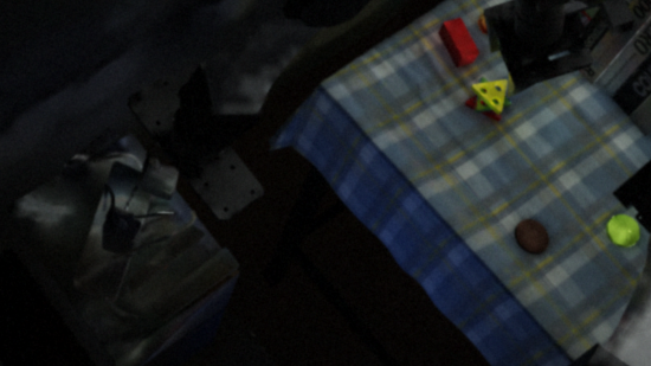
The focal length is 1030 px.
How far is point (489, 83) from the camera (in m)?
1.384
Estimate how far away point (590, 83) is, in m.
1.463
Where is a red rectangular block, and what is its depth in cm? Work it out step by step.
Location: (451, 40)
Edges: (448, 21), (469, 63)
Apparent size = sqrt((469 - 448)^2 + (63 - 21)^2) = 47 px
Real size: about 6.5 cm
Distance = focal length * real size / apparent size = 1030 * 6.5 / 47 = 142.4 cm
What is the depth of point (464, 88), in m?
1.409
